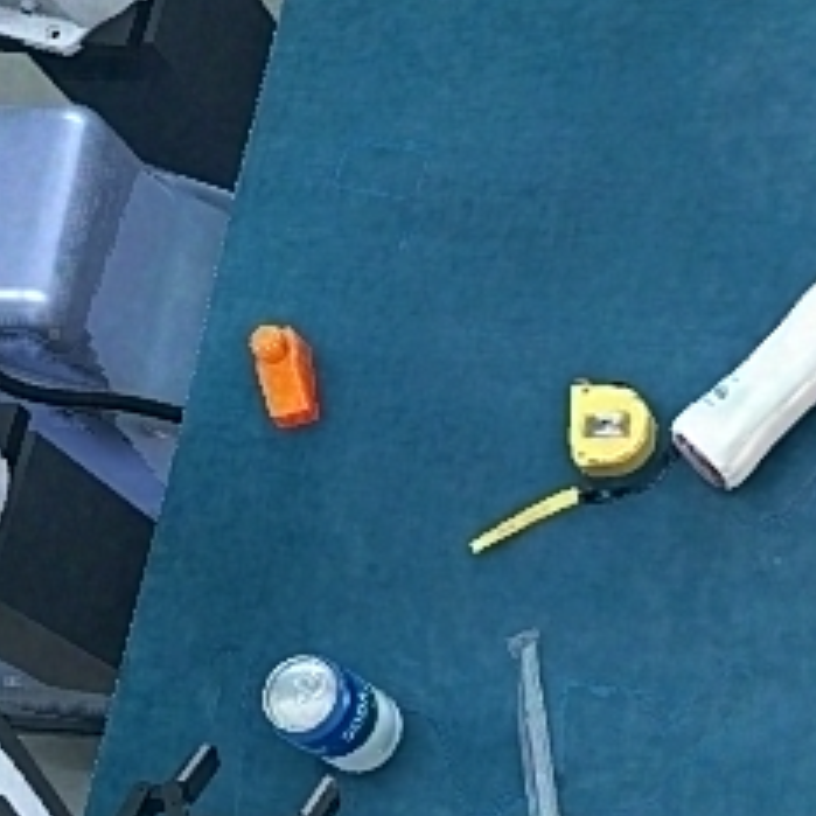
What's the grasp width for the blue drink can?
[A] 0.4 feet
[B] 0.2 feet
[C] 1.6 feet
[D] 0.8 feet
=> B
